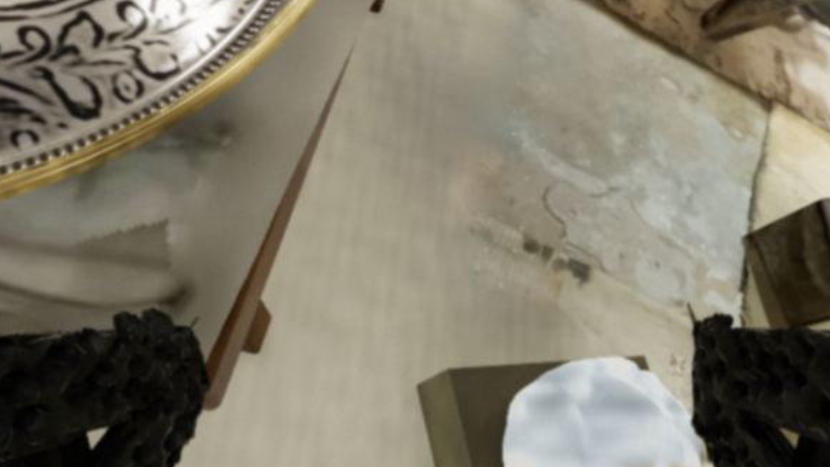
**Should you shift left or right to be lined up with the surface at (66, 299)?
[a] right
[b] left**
[b] left

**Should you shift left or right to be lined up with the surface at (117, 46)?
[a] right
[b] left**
[b] left

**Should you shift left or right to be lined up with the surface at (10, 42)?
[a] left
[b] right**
[a] left

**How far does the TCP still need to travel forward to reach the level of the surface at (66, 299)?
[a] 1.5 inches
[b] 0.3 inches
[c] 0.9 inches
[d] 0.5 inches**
[a] 1.5 inches

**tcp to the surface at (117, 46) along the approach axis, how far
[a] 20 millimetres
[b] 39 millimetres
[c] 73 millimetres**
[c] 73 millimetres

